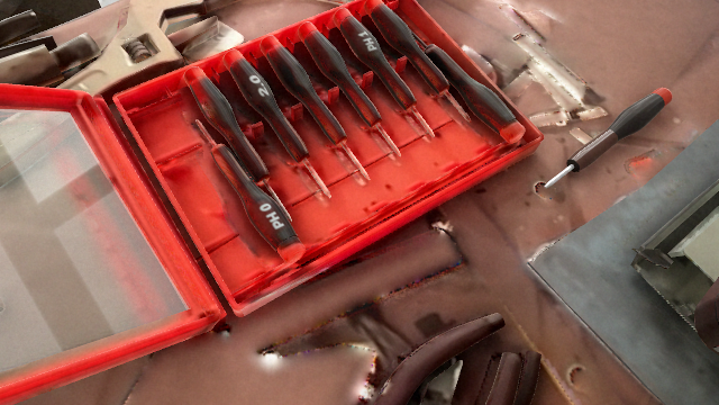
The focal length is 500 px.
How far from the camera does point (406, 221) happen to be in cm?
24.9

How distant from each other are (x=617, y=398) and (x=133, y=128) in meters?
0.262

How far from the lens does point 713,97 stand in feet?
1.028

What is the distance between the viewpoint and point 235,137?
0.254 m

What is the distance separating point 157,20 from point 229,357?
195 mm

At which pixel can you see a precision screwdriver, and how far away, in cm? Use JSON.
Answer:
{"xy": [360, 46], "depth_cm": 28.7}

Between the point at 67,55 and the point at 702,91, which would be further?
the point at 702,91

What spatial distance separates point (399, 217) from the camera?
24.1 centimetres

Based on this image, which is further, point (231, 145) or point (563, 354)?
point (231, 145)

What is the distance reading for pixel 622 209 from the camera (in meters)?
0.268

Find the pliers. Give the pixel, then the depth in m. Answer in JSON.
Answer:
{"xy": [429, 353], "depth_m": 0.215}

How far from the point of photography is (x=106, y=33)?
29.7 centimetres

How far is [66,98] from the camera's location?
0.777 feet

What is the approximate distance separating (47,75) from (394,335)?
22.5cm

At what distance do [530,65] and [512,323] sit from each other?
16.5cm

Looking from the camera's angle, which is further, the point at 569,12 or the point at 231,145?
the point at 569,12

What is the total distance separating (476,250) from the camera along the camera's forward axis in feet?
0.827

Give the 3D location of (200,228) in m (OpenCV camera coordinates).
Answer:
(-0.077, 0.013, 0.242)

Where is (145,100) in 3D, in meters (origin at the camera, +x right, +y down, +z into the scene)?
(-0.116, -0.055, 0.272)
